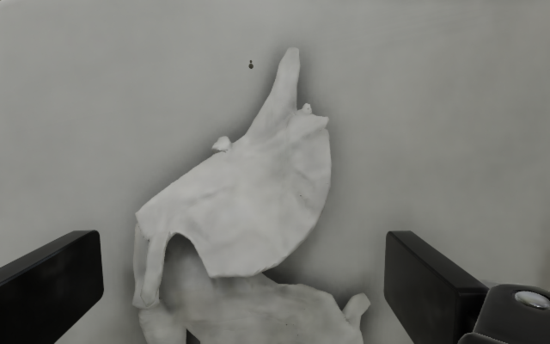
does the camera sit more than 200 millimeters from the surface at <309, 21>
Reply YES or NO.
NO

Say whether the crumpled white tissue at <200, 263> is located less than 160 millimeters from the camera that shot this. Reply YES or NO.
YES

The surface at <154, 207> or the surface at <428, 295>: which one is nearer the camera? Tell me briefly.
Going with the surface at <428, 295>.

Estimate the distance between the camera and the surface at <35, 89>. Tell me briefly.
Its depth is about 118 millimeters.

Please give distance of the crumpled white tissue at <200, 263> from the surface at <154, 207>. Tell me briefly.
Around 25 millimeters.

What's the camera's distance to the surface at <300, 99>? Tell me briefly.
About 119 millimeters.

